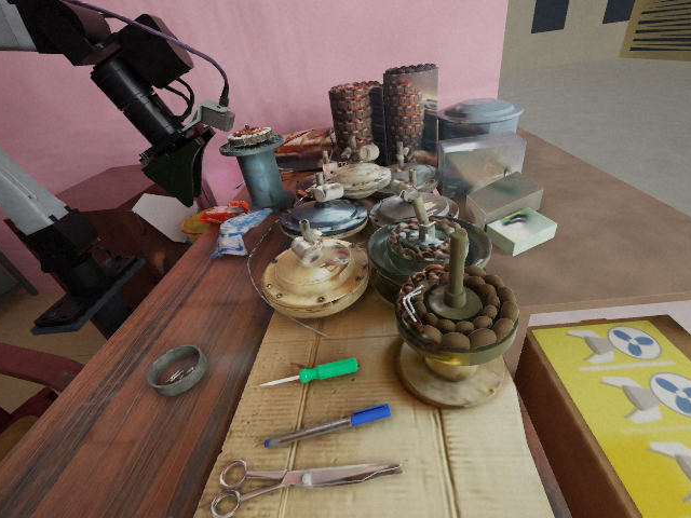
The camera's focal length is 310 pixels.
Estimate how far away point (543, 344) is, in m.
0.581
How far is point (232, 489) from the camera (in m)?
0.308
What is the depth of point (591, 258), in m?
0.547
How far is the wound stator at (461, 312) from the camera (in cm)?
34.2
